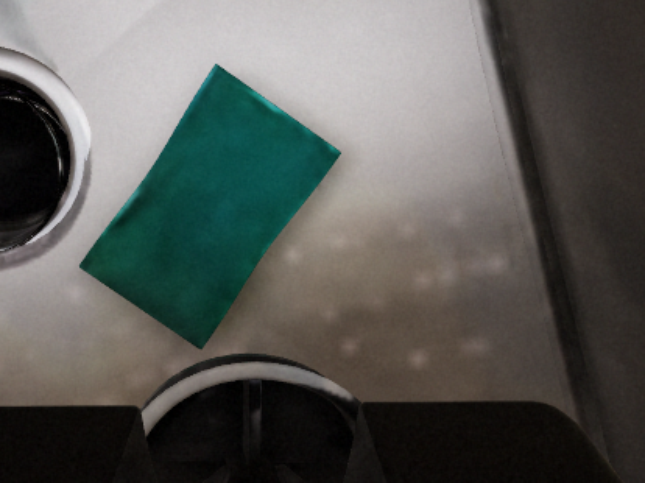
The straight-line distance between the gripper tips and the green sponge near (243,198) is 11.2 centimeters.
